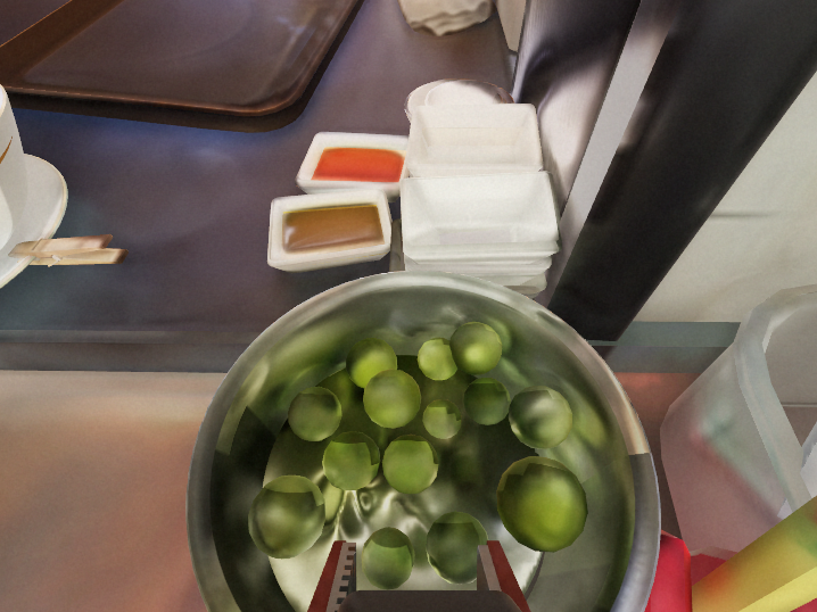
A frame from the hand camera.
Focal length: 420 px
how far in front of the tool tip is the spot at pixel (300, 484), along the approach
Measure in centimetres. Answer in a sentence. Depth-wise, along the approach, the spot at pixel (300, 484) lies in front of the fingers by 4 centimeters.
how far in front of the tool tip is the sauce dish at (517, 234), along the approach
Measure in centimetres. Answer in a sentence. Depth-wise, along the approach, the sauce dish at (517, 234) lies in front of the fingers by 12 centimeters.
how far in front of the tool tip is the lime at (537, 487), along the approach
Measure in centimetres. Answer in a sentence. Depth-wise, along the approach, the lime at (537, 487) lies in front of the fingers by 2 centimeters.
